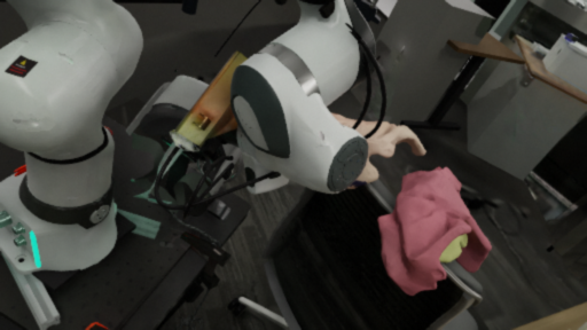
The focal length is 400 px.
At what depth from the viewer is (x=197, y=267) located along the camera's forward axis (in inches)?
30.44

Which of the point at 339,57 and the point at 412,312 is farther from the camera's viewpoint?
the point at 412,312

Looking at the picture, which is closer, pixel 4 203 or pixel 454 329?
pixel 4 203

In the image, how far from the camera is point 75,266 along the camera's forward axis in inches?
25.16

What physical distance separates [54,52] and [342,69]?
29.4 cm

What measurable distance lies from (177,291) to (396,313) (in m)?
0.47

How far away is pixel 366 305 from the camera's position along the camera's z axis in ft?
3.10

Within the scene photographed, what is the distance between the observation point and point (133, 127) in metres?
0.71

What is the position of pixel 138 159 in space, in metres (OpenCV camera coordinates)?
(-0.356, -0.012, 0.923)

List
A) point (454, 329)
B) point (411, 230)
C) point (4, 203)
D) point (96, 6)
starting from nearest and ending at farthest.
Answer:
point (96, 6), point (411, 230), point (4, 203), point (454, 329)

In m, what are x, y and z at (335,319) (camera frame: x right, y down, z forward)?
(0.103, 0.380, 0.993)

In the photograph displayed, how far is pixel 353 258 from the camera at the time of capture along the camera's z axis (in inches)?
36.98

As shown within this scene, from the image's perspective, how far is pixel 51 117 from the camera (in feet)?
1.27

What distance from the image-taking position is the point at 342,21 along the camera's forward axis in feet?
1.43

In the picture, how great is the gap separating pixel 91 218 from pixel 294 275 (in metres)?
0.63

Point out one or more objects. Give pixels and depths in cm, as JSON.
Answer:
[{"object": "pink clothes", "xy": [437, 218], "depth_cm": 55.8}]

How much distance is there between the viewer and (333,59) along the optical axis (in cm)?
42.7

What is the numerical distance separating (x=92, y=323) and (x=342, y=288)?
561mm
